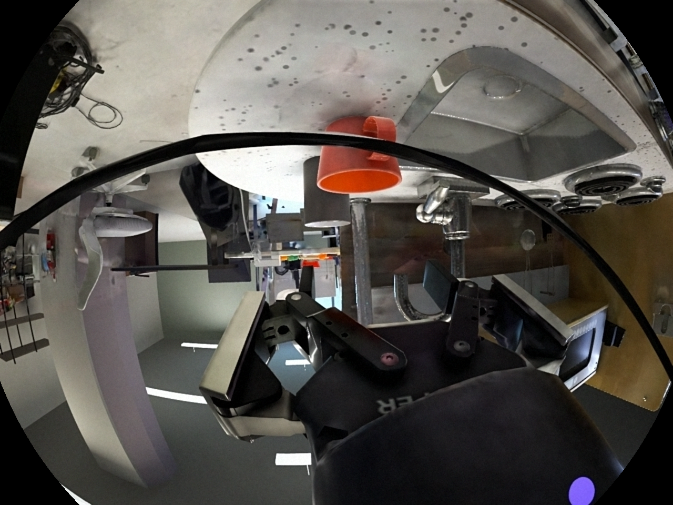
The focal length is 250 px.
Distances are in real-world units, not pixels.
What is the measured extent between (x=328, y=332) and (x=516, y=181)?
1.087 ft

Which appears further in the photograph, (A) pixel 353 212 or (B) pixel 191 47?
(B) pixel 191 47

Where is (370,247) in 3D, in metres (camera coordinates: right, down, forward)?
(0.059, -0.009, 0.427)

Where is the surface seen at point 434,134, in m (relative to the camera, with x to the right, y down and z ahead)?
(0.108, -0.130, 0.240)

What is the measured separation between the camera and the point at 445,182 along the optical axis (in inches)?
9.46

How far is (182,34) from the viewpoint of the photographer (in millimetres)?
417

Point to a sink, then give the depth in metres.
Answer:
(543, 121), 0.205 metres

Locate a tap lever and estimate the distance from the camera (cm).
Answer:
(439, 194), 24.6 cm

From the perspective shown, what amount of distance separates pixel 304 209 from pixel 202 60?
2.584 feet

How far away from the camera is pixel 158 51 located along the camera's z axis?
44.4 centimetres

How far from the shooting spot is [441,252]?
44.2 cm

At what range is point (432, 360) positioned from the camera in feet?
0.24

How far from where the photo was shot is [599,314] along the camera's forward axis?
1.051ft

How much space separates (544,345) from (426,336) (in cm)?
5.2

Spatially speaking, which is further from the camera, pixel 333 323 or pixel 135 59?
pixel 135 59

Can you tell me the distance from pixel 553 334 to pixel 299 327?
0.375 feet

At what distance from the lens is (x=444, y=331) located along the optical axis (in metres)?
0.09

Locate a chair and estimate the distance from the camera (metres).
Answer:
(103, 221), 0.928 metres

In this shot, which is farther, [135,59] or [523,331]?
[135,59]

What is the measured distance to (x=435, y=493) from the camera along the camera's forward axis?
2.1 centimetres
